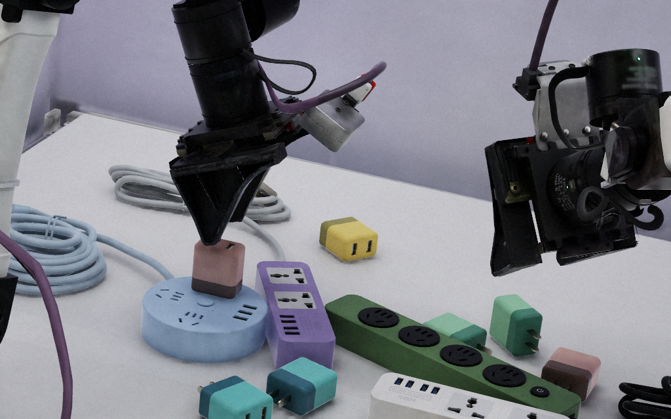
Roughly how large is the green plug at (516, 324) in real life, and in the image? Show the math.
True size ≈ 5.5 cm
Endpoints: (512, 354), (520, 297)
Size in pixels = √((520 − 512)² + (354 − 297)²) = 58 px
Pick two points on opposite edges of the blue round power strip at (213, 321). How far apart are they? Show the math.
True size ≈ 10.7 cm
Endpoints: (141, 314), (265, 326)
Size in pixels = √((265 − 141)² + (326 − 314)²) = 125 px
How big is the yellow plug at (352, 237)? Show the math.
True size ≈ 6.0 cm
Endpoints: (319, 244), (377, 233)
Size in pixels = √((377 − 319)² + (244 − 233)²) = 59 px
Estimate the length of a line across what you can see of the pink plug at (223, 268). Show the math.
True size ≈ 4.5 cm
Endpoints: (192, 266), (243, 270)
Size in pixels = √((243 − 192)² + (270 − 266)²) = 51 px
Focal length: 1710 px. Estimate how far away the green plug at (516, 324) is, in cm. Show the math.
Distance = focal length × true size ÷ size in pixels = 1710 × 5.5 ÷ 58 = 162.2 cm
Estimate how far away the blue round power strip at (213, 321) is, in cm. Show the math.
Distance = focal length × true size ÷ size in pixels = 1710 × 10.7 ÷ 125 = 146.4 cm
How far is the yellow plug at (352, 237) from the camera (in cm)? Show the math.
Distance = focal length × true size ÷ size in pixels = 1710 × 6.0 ÷ 59 = 173.9 cm
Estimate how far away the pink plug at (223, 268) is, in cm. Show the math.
Distance = focal length × true size ÷ size in pixels = 1710 × 4.5 ÷ 51 = 150.9 cm
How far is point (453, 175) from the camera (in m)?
1.910
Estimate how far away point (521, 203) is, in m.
1.356
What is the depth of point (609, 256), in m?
1.750
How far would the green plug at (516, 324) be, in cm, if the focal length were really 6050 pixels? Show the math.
Distance = focal length × true size ÷ size in pixels = 6050 × 5.5 ÷ 58 = 573.7 cm
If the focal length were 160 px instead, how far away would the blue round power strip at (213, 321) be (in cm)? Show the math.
Distance = focal length × true size ÷ size in pixels = 160 × 10.7 ÷ 125 = 13.7 cm
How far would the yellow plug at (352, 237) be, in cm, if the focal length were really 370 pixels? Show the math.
Distance = focal length × true size ÷ size in pixels = 370 × 6.0 ÷ 59 = 37.6 cm
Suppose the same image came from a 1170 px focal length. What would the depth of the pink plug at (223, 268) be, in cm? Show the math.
Distance = focal length × true size ÷ size in pixels = 1170 × 4.5 ÷ 51 = 103.2 cm
